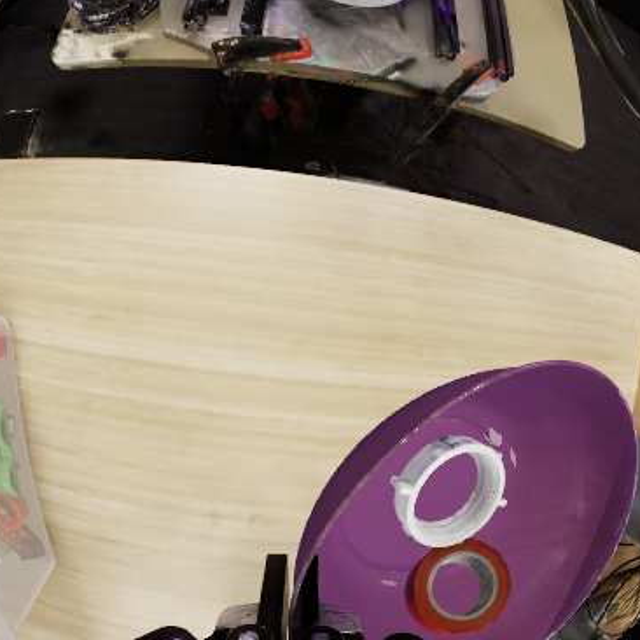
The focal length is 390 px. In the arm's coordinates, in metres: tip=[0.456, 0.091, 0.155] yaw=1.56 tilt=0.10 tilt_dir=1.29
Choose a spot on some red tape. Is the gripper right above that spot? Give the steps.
Red tape: at (422, 607)
Going straight down, the gripper lands at: (279, 415)
Error right in the image ≈ 0.057 m
Error up in the image ≈ -0.041 m
Image right, in the arm's axes = (cos(yaw), sin(yaw)) = (cos(1.56), sin(1.56)) = (0.011, 1.000)
Image up, in the arm's axes = (-sin(yaw), cos(yaw)) = (-1.000, 0.011)
Move = error right · image right + error up · image up = 0.057 · (0.011, 1.000) + (-0.041) · (-1.000, 0.011) = (0.042, 0.057) m
Goal = tip + move = (0.456, 0.091) + (0.042, 0.057) = (0.498, 0.148) m
Distance to move = √(0.042² + 0.057²) = 0.071 m
Lined up (within 0.02 m)? 0.071 ≥ 0.02, so no
